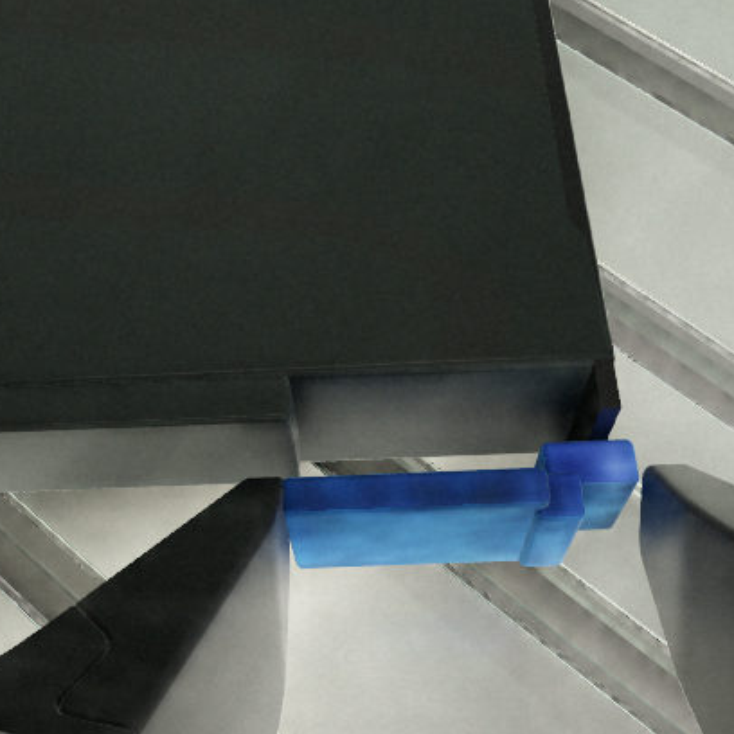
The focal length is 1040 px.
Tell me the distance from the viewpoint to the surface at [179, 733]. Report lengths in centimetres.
6.6 cm.
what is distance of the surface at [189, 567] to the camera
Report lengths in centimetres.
8.2 cm.
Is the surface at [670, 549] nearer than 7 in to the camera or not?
Yes.
